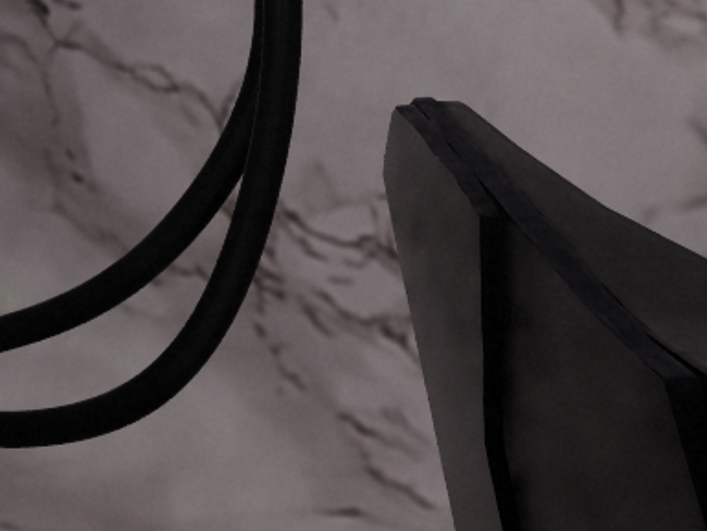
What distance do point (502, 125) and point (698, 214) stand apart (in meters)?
0.046

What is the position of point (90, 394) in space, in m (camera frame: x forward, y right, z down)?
(0.306, -0.061, 0.030)

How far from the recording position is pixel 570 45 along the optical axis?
11.39 inches

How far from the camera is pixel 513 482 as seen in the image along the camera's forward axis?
0.117 m

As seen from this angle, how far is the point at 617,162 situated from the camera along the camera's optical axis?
293mm

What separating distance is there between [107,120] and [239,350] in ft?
0.198

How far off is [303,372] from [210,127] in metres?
0.059

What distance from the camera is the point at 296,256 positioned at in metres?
0.299

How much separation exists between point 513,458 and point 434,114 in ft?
0.131

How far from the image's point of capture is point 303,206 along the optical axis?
11.70 inches

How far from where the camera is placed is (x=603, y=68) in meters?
0.290

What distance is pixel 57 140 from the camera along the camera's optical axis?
297mm

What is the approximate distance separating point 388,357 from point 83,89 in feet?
0.300

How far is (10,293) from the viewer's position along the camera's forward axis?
0.303m

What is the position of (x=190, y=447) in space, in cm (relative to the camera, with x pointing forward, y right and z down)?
(30.7, -3.8, 4.2)

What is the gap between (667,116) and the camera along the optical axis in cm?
29.1

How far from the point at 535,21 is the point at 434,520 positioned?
0.373 ft

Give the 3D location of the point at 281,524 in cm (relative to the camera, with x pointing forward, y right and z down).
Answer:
(30.9, -1.7, 6.0)
